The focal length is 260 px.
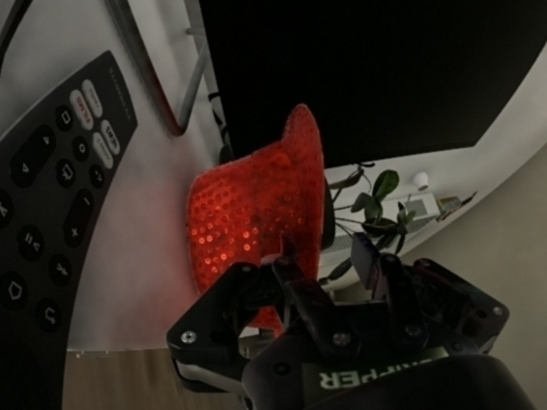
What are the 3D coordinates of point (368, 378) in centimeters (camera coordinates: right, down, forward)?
(2.7, 4.9, 6.0)

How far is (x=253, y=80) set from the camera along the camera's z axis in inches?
10.94

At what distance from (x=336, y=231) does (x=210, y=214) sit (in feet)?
3.817

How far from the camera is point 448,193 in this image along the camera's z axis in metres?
1.473

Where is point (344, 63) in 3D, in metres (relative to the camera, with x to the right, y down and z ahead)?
(0.086, -0.170, 0.277)

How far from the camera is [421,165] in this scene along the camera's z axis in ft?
3.490

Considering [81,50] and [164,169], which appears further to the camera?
[164,169]

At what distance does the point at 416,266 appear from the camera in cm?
11.7

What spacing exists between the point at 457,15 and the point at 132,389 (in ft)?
4.743

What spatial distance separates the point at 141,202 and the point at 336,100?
289 mm

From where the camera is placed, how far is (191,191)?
0.214 m

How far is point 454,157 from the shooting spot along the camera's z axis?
103.3cm

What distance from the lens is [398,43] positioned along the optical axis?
0.254 meters

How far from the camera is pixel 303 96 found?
31.5 cm

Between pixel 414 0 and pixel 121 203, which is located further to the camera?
pixel 414 0

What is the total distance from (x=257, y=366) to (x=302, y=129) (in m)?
0.159

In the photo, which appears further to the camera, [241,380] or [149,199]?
[149,199]

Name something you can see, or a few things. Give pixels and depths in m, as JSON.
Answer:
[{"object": "potted plant", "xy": [389, 180], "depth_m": 0.617}]
